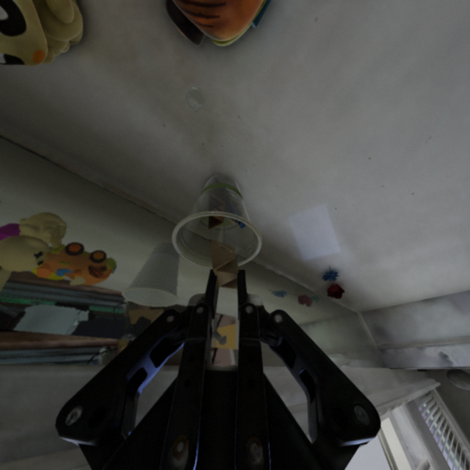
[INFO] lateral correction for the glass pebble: left
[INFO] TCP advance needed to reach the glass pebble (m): 0.091
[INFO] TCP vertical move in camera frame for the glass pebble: up
